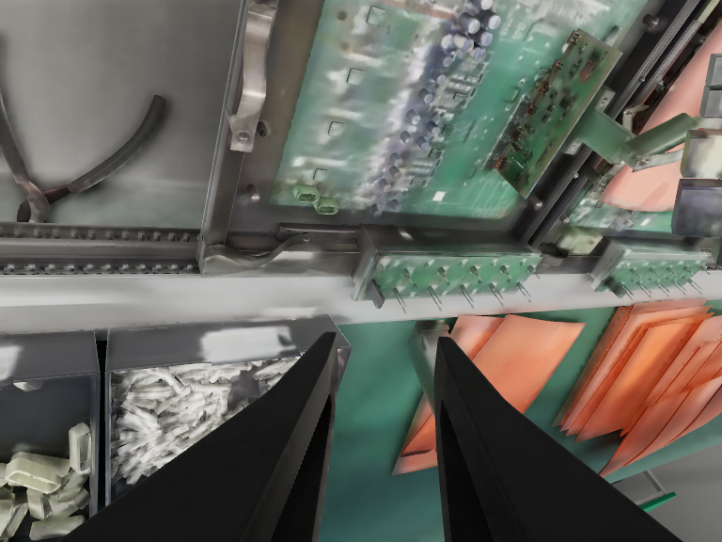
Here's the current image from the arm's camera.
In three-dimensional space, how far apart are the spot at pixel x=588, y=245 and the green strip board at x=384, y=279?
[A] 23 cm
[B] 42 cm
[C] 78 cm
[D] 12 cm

A

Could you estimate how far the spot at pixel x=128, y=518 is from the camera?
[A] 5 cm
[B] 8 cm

A

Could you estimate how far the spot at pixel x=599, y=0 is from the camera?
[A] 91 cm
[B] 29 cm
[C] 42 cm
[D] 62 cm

B

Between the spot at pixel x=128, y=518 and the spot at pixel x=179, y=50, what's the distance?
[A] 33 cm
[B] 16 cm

A

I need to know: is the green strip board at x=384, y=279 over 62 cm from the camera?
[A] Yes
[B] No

B

